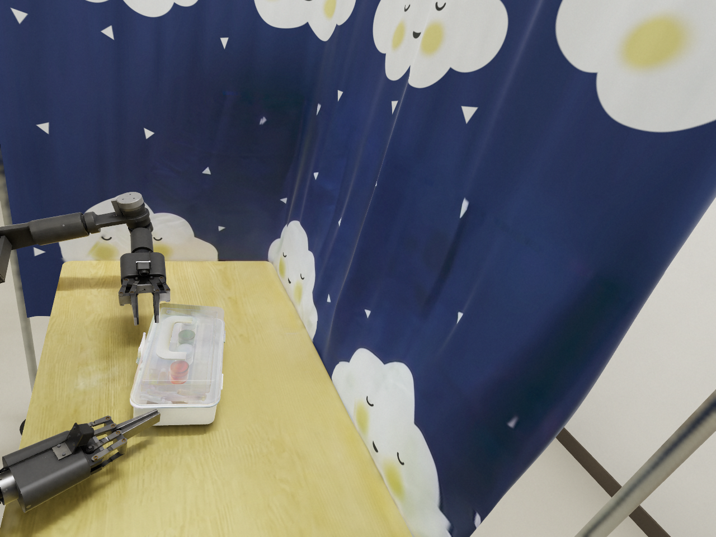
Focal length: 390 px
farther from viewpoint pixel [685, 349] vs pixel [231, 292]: pixel [685, 349]
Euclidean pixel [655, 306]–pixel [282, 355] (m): 1.6
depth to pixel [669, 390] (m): 1.7
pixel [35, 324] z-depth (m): 1.8
